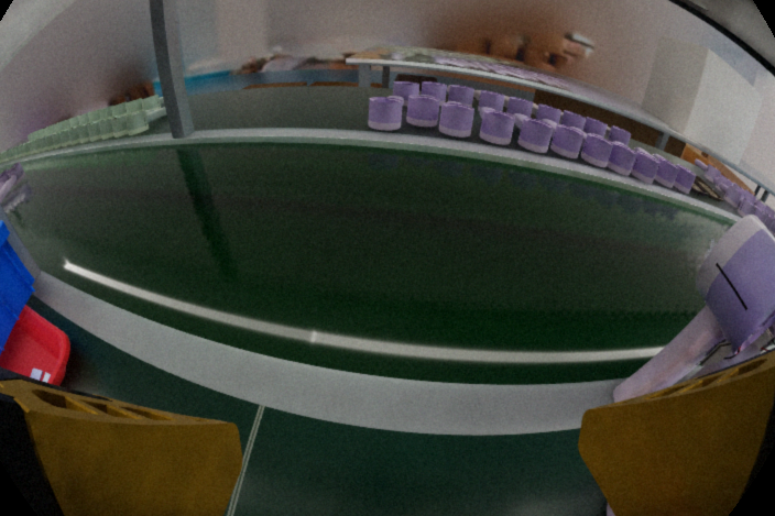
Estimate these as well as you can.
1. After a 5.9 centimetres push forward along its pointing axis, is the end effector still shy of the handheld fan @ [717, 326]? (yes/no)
no
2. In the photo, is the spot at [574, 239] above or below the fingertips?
above
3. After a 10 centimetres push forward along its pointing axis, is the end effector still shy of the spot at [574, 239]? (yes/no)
yes
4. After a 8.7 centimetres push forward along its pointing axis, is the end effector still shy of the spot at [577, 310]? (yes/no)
yes
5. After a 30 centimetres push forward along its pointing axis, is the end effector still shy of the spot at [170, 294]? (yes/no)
no
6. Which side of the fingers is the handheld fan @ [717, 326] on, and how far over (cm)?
18.3 centimetres to the right
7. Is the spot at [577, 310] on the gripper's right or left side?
right
